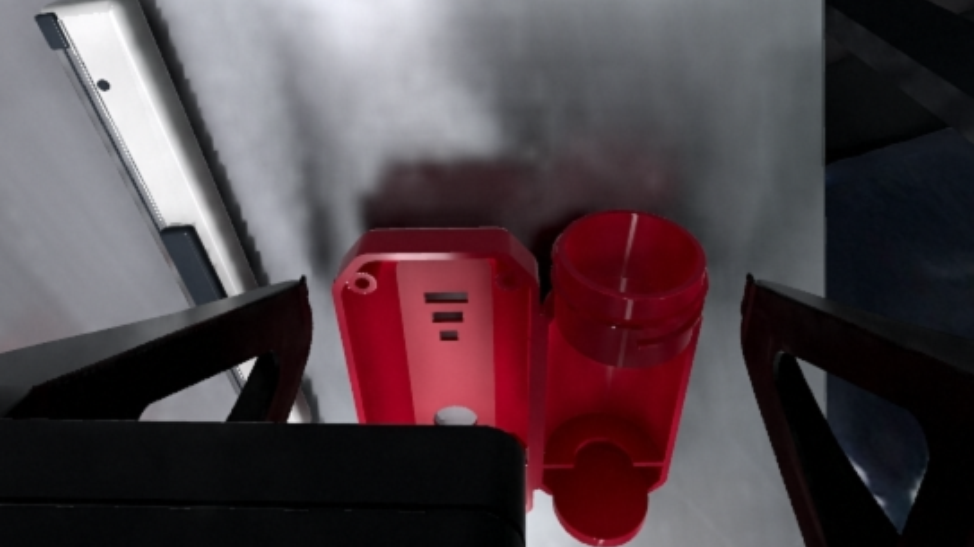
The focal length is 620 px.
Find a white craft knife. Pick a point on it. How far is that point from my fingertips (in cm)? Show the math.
Where the fingertips would meet: pixel (524, 306), depth: about 13.5 cm
White craft knife: pixel (126, 121), depth: about 11.4 cm
Ahead = object depth - fingertip depth = 11.4 - 13.5 = -2.1 cm
Right of the fingertips: about -7.3 cm
Down from the fingertips: about -3.7 cm
Total distance = sqrt(ahead^2 + right^2 + down^2) = sqrt((-2.1)^2 + (-7.3)^2 + (-3.7)^2) = 8.4 cm
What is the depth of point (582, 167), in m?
0.128
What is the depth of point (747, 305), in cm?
13.3
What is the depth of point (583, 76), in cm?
11.8
